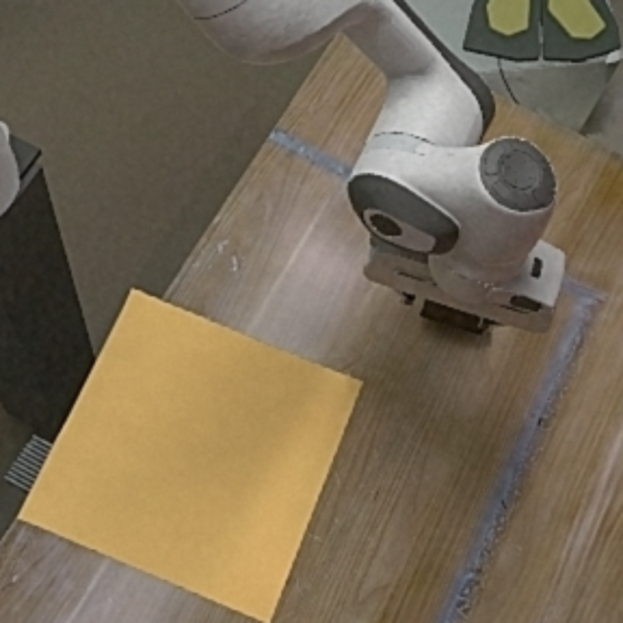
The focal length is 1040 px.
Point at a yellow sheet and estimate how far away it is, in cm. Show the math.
Pixel: (148, 485)
Edge pixels: (73, 404), (315, 502)
Apparent size = √((315 − 73)² + (502 − 404)²) = 261 px
Physical size ≈ 30.2 cm
Distance = focal length × physical size / apparent size = 1040 × 30.2 / 261 = 120.3 cm
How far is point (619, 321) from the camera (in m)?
1.30
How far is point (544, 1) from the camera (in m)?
2.19
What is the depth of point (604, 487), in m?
1.21
